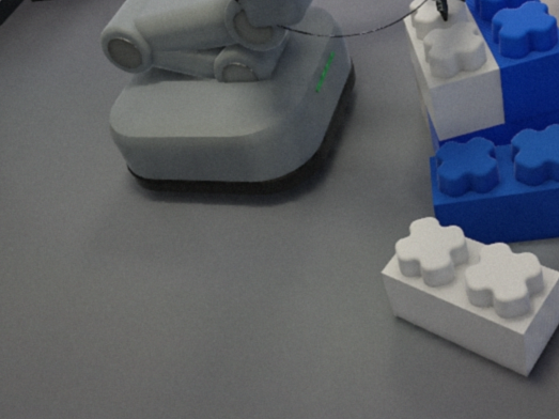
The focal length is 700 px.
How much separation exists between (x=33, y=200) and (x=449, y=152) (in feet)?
4.310

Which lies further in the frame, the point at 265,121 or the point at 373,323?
the point at 265,121

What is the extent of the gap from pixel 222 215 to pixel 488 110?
2.388 feet

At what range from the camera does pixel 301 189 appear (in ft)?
6.085

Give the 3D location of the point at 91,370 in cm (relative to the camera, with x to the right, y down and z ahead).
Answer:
(-44.2, 37.8, 164.4)

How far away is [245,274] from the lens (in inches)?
67.32

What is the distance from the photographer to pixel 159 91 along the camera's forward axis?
1894mm

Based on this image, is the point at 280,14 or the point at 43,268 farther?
the point at 43,268

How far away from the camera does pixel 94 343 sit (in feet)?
5.572

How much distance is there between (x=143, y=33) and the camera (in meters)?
1.813

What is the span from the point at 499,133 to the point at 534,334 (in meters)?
0.521

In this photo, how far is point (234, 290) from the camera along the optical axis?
66.34 inches

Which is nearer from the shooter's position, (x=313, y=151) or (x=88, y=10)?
(x=313, y=151)

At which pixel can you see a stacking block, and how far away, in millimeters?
(471, 81), 1508 millimeters

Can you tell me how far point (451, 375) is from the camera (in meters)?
1.374

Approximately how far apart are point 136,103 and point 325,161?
535 millimetres

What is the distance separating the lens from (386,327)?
4.892ft

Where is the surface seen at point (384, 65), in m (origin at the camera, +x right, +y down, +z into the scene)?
(0.314, -0.431, 2.118)
